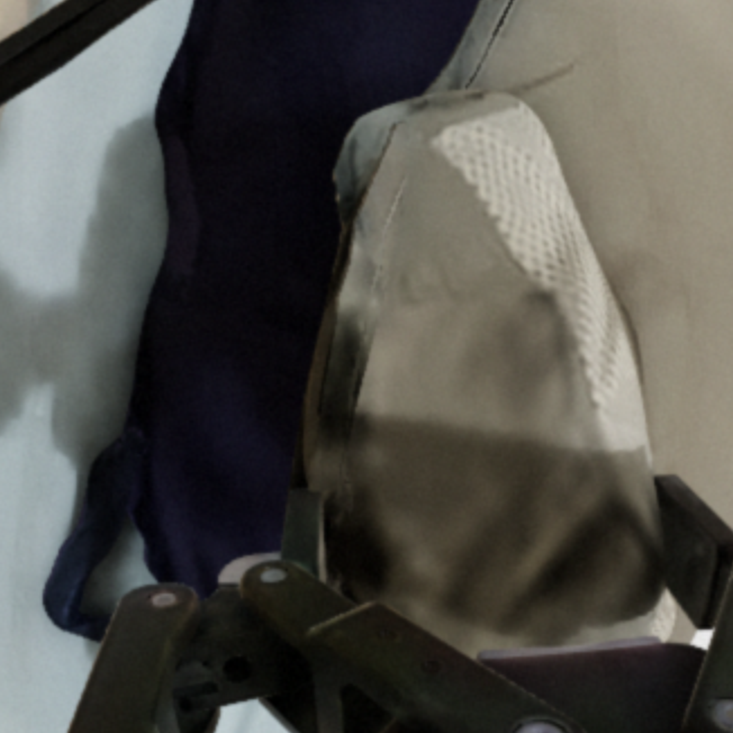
From where the camera sits, does point [446, 324] lie nearer than point [650, 149]? Reply YES or NO.
=> YES.
distance from camera to point [86, 520]? Give it in millimeters.
=> Somewhere near 292 millimeters.
What's the range from the camera to the hat at [572, 318]? Give it in millimeters.
=> Close to 141 millimeters.
Kindly provide the distance between the hat at [572, 318] and point [221, 459]. Give it in millimeters.
=> ~191 millimeters
If I drew a straight line from point [48, 255] to point [86, 520], how long would it be? Give it in millimeters.
=> About 123 millimeters.
